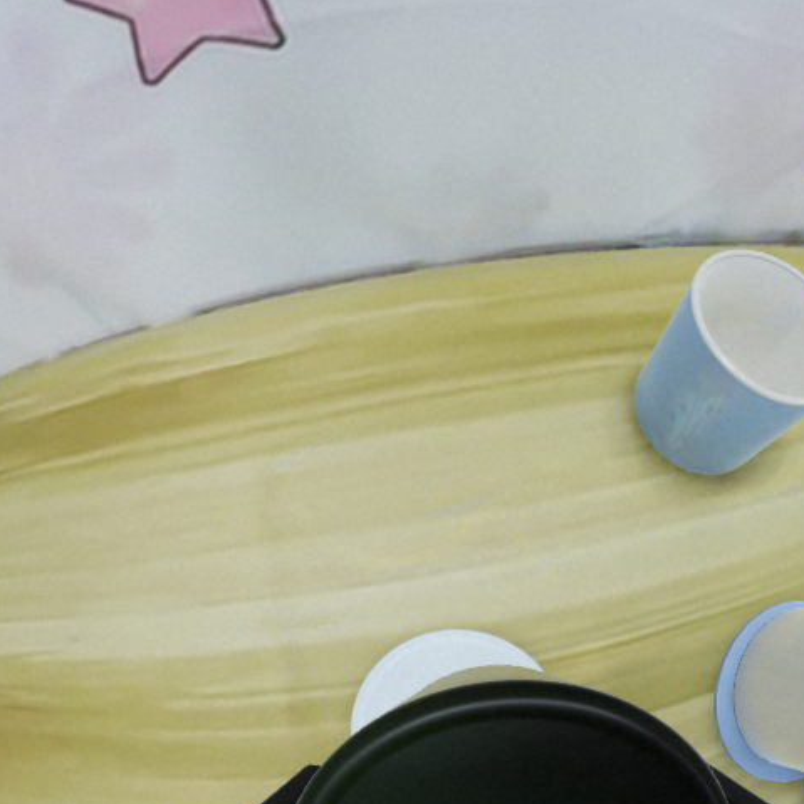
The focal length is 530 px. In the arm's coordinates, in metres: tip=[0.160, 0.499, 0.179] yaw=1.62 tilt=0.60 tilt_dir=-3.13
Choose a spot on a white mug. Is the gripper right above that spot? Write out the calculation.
White mug: at (793, 689)
Where the gripper would land: (484, 717)
Gap right in the picture ≈ 0.124 m
Gap up in the picture ≈ 0.005 m
Picture right, in the arm's axes = (cos(yaw), sin(yaw)) = (cos(1.62), sin(1.62)) = (-0.049, 0.999)
Picture up, in the arm's axes = (-sin(yaw), cos(yaw)) = (-0.999, -0.049)
Move = gap right × picture right + gap up × picture up = 0.124 × (-0.049, 0.999) + 0.005 × (-0.999, -0.049) = (-0.011, 0.124) m
Target = tip + move = (0.160, 0.499) + (-0.011, 0.124) = (0.149, 0.623) m
Distance to move = √((-0.011)² + 0.124²) = 0.124 m
Lined up (within 0.02 m)? 0.124 ≥ 0.02, so no
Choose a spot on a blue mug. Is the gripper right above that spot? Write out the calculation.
Blue mug: at (720, 366)
Where the gripper would land: (484, 717)
Gap right in the picture ≈ 0.091 m
Gap up in the picture ≈ 0.133 m
Picture right, in the arm's axes = (cos(yaw), sin(yaw)) = (cos(1.62), sin(1.62)) = (-0.049, 0.999)
Picture up, in the arm's axes = (-sin(yaw), cos(yaw)) = (-0.999, -0.049)
Move = gap right × picture right + gap up × picture up = 0.091 × (-0.049, 0.999) + 0.133 × (-0.999, -0.049) = (-0.137, 0.084) m
Target = tip + move = (0.160, 0.499) + (-0.137, 0.084) = (0.023, 0.583) m
Distance to move = √((-0.137)² + 0.084²) = 0.161 m
Lined up (within 0.02 m)? 0.161 ≥ 0.02, so no
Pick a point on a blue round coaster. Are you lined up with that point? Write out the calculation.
Blue round coaster: at (747, 756)
Where the gripper would land: (484, 717)
Gap right in the picture ≈ 0.132 m
Gap up in the picture ≈ -0.035 m
Picture right, in the arm's axes = (cos(yaw), sin(yaw)) = (cos(1.62), sin(1.62)) = (-0.049, 0.999)
Picture up, in the arm's axes = (-sin(yaw), cos(yaw)) = (-0.999, -0.049)
Move = gap right × picture right + gap up × picture up = 0.132 × (-0.049, 0.999) + (-0.035) × (-0.999, -0.049) = (0.028, 0.134) m
Target = tip + move = (0.160, 0.499) + (0.028, 0.134) = (0.188, 0.633) m
Distance to move = √(0.028² + 0.134²) = 0.137 m
Lined up (within 0.02 m)? 0.137 ≥ 0.02, so no
